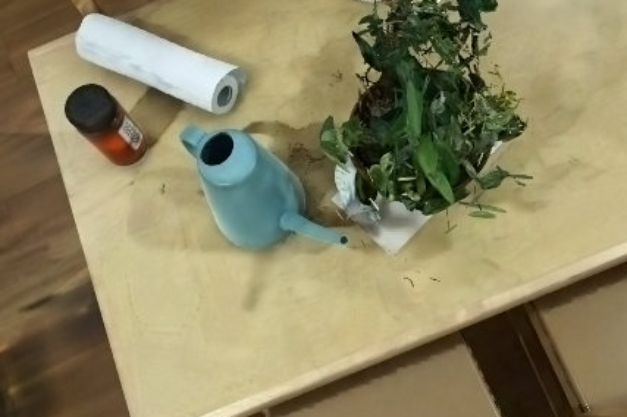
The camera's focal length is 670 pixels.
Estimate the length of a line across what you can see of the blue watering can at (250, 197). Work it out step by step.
Actual span ≈ 13.5 cm
Edge pixels: (218, 226), (287, 167)
Span in the image = √((287 − 218)² + (226 − 167)²) = 91 px
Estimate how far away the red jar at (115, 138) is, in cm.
104.9
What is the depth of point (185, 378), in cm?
99.6
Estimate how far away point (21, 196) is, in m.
1.958
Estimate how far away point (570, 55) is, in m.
1.059
